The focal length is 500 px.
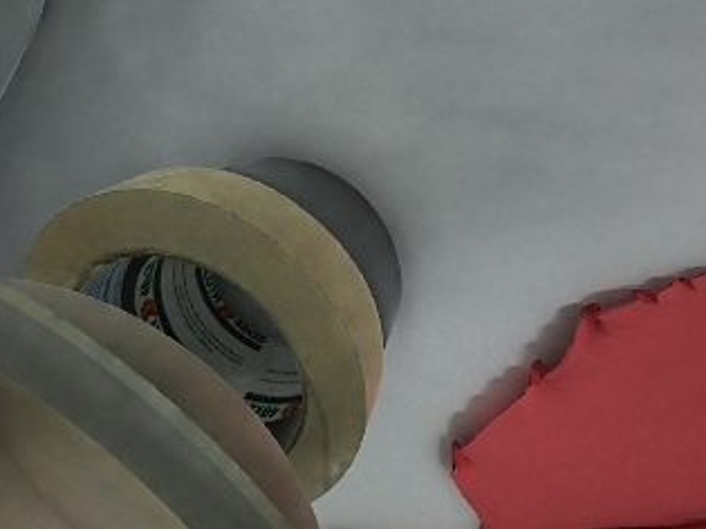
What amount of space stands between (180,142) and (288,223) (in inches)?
3.80

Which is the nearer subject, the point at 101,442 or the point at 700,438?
the point at 101,442

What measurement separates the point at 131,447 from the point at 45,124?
210mm

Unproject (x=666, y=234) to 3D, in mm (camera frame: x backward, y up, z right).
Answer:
(-166, 11, 103)

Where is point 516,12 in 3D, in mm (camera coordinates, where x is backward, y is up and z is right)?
(-150, 78, 49)

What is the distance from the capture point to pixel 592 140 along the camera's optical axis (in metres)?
0.160

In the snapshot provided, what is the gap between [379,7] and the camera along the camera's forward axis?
160 millimetres

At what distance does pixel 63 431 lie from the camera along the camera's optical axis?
0.133m

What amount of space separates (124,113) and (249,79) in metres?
0.061

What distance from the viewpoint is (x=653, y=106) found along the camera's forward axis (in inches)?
5.94

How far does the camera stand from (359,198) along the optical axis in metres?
0.187

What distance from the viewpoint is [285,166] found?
0.182m

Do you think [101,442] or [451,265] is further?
[451,265]

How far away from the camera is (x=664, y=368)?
0.181m

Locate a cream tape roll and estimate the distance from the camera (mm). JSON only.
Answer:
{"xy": [305, 267], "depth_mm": 125}

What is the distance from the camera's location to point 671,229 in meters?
0.165

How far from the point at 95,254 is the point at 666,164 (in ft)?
0.573
